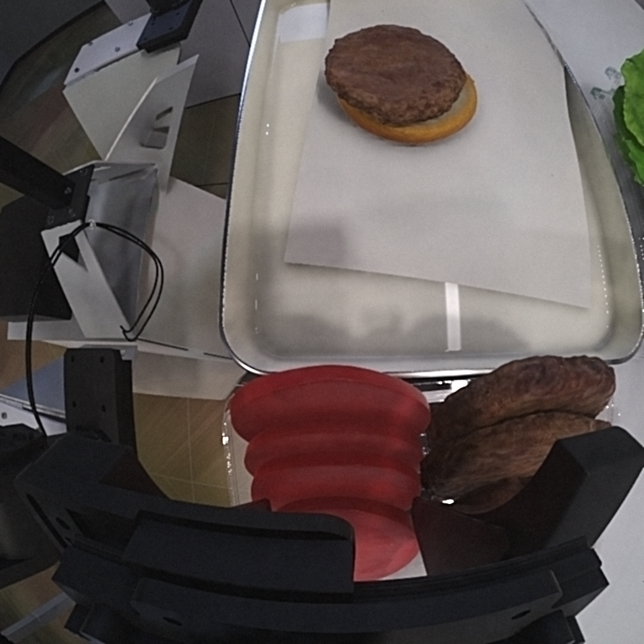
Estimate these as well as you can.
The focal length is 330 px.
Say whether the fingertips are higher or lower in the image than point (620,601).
The fingertips are higher in the image.
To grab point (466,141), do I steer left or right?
Right, no doubt.
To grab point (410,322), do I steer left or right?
Right, no doubt.
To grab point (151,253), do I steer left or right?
Left, no doubt.
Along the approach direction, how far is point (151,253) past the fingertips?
28.4 centimeters in the pointing direction.
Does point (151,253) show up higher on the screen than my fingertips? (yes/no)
Yes.
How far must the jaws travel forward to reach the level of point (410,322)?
6.7 centimeters forward.
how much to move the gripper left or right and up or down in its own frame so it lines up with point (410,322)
Move the gripper 3.8 centimeters right and 7.2 centimeters up.
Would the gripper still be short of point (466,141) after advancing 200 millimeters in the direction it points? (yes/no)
No.
